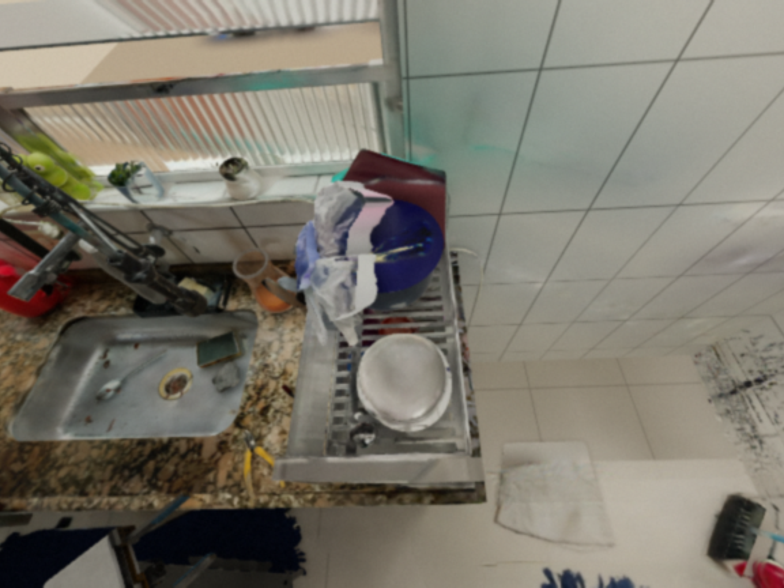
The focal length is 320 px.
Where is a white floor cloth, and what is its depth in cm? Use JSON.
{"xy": [547, 504], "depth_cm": 131.2}
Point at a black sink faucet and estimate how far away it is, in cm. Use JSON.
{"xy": [153, 279], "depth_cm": 52.7}
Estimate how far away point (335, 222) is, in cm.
48.7
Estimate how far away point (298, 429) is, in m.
0.482
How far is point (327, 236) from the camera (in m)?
0.492
